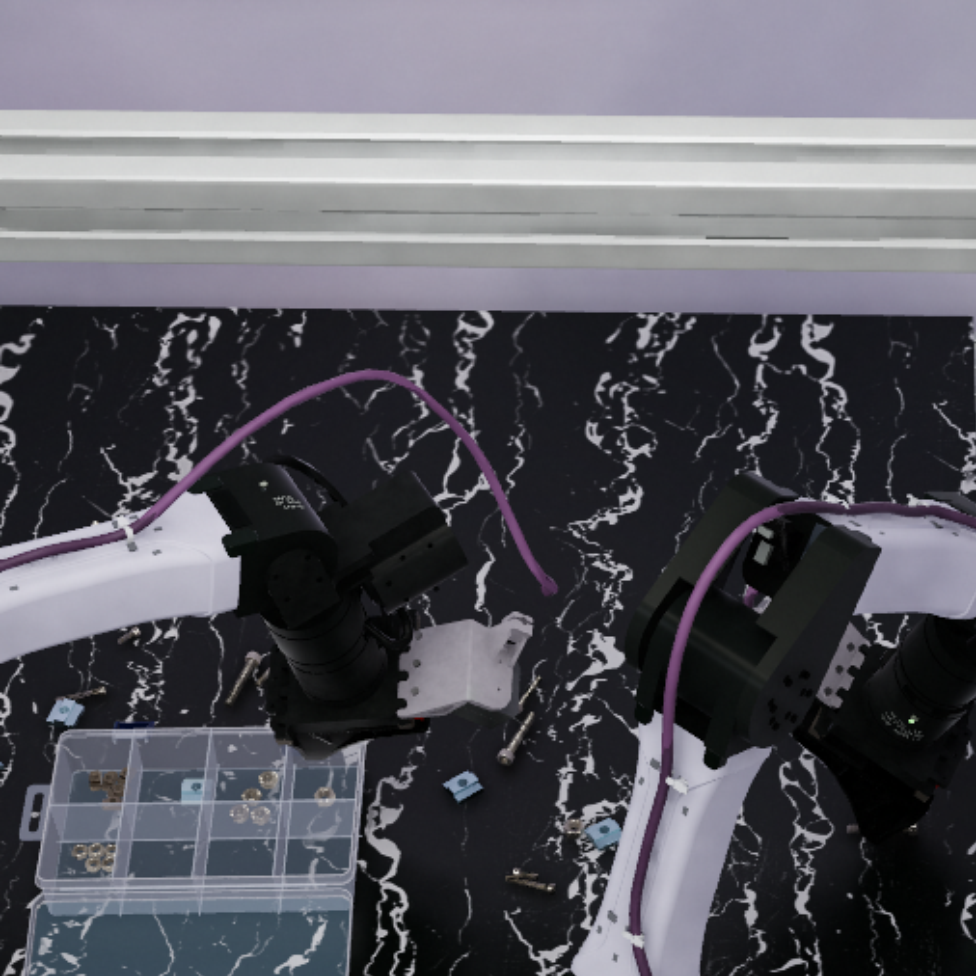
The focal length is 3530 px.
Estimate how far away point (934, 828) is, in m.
2.318
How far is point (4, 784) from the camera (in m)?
2.358
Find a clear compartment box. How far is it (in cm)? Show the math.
Position in the image: (170, 944)
Opposite edges: (33, 901), (352, 912)
Span in pixels = √((352 - 33)² + (912 - 901)²) = 319 px
True span ≈ 20.5 cm
Distance = focal length × true span / span in pixels = 3530 × 20.5 / 319 = 226.8 cm
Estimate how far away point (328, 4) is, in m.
2.510
